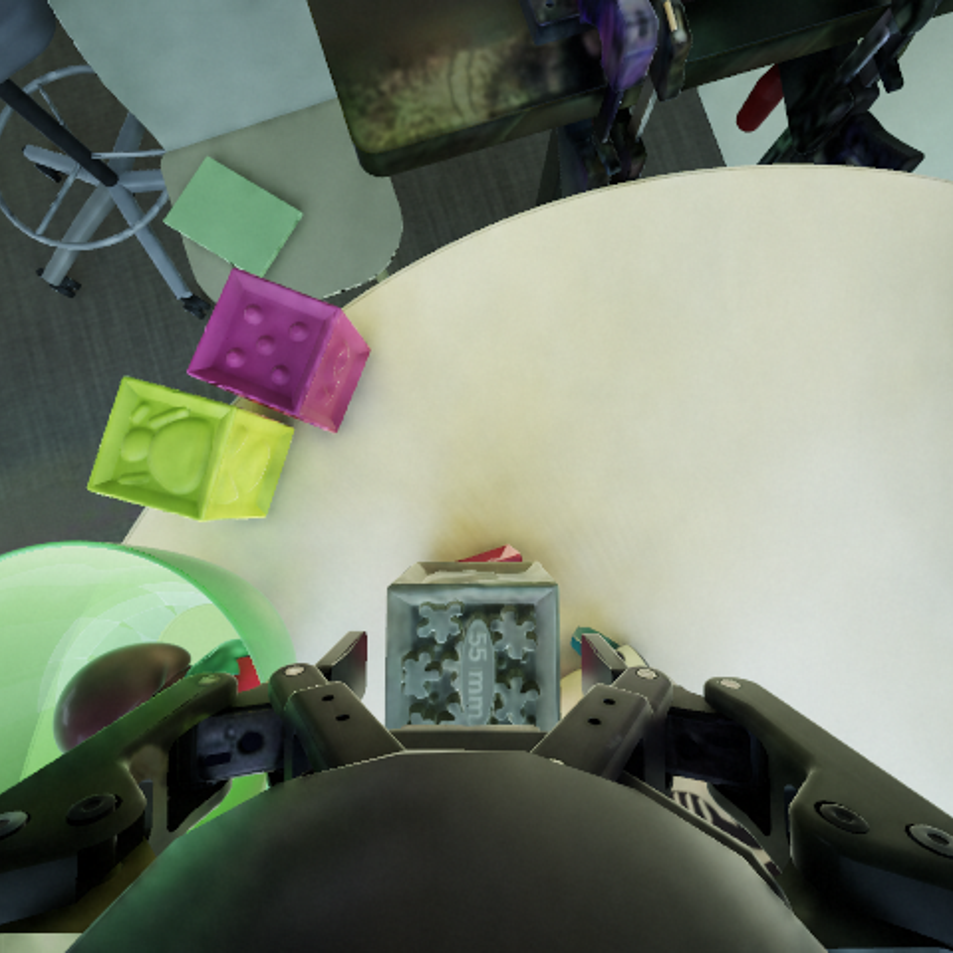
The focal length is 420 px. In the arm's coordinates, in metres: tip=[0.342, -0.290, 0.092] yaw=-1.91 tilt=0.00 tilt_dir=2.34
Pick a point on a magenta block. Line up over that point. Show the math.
Magenta block: at (286, 334)
Where the gripper would land: (476, 637)
Offset right in the image ≈ -0.089 m
Offset up in the image ≈ 0.136 m
Image right, in the arm's axes = (cos(yaw), sin(yaw)) = (cos(-1.91), sin(-1.91)) = (-0.333, -0.943)
Image up, in the arm's axes = (-sin(yaw), cos(yaw)) = (0.943, -0.333)
Move = offset right × image right + offset up × image up = -0.089 × (-0.333, -0.943) + 0.136 × (0.943, -0.333) = (0.158, 0.039) m
Target = tip + move = (0.342, -0.290) + (0.158, 0.039) = (0.500, -0.251) m
Length of the move = √(0.158² + 0.039²) = 0.163 m
Already lined up (within 0.02 m)? 0.163 ≥ 0.02, so no
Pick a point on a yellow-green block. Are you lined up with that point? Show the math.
Yellow-green block: at (163, 427)
Where the gripper would land: (476, 637)
Offset right in the image ≈ -0.144 m
Offset up in the image ≈ 0.091 m
Image right, in the arm's axes = (cos(yaw), sin(yaw)) = (cos(-1.91), sin(-1.91)) = (-0.333, -0.943)
Image up, in the arm's axes = (-sin(yaw), cos(yaw)) = (0.943, -0.333)
Move = offset right × image right + offset up × image up = -0.144 × (-0.333, -0.943) + 0.091 × (0.943, -0.333) = (0.134, 0.105) m
Target = tip + move = (0.342, -0.290) + (0.134, 0.105) = (0.476, -0.185) m
Length of the move = √(0.134² + 0.105²) = 0.170 m
Lined up (within 0.02 m)? 0.170 ≥ 0.02, so no
